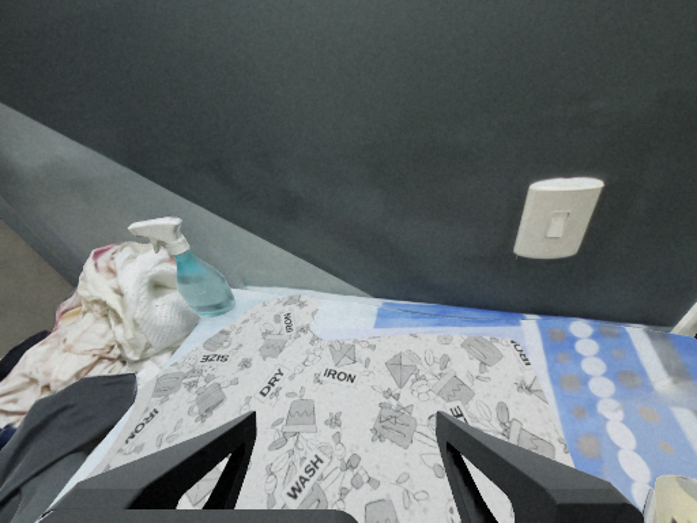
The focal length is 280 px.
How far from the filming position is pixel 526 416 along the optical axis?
13.87 inches

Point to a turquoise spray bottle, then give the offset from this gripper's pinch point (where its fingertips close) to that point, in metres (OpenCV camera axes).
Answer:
(213, 300), offset (-0.264, -0.004, 0.405)

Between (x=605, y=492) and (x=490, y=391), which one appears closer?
(x=605, y=492)

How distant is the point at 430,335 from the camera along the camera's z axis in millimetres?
463

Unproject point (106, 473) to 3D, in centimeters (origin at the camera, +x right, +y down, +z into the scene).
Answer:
(-6.3, 5.6, 7.3)

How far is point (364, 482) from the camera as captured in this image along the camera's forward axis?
32.4 cm

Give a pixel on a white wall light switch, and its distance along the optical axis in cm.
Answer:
(550,206), 35.7 cm

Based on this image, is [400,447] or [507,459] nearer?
[507,459]

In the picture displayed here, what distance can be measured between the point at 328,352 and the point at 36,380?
597mm

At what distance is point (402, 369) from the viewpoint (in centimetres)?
42.4

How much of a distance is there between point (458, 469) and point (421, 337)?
1.171 ft

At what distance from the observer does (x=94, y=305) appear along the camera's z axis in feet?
2.11

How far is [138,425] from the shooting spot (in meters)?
0.42

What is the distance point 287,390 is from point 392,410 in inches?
6.31

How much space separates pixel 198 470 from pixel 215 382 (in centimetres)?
42.6

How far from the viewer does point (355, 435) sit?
364 mm

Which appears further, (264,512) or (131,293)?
(131,293)

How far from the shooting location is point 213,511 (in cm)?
6.0

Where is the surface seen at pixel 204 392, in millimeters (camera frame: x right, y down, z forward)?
(-229, 210, 443)
